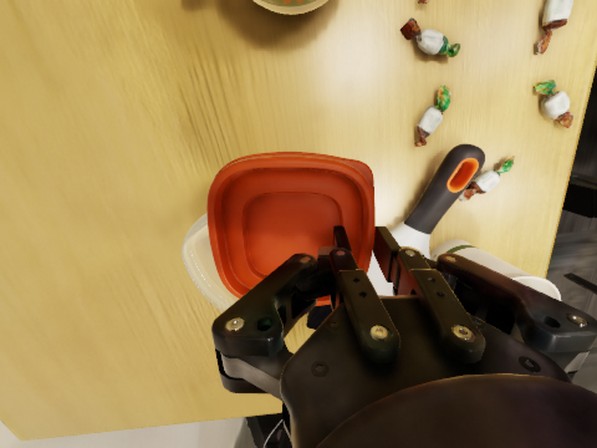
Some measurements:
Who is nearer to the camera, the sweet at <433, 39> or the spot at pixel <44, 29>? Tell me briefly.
Pretty sure it's the sweet at <433, 39>.
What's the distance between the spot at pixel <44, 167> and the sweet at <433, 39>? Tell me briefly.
My estimate is 0.429m.
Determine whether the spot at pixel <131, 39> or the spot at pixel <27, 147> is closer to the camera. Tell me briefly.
The spot at pixel <131, 39> is nearer the lens.
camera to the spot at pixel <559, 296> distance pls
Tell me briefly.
It's roughly 0.199m from the lens.
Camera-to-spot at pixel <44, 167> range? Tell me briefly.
Looks like 0.306m.
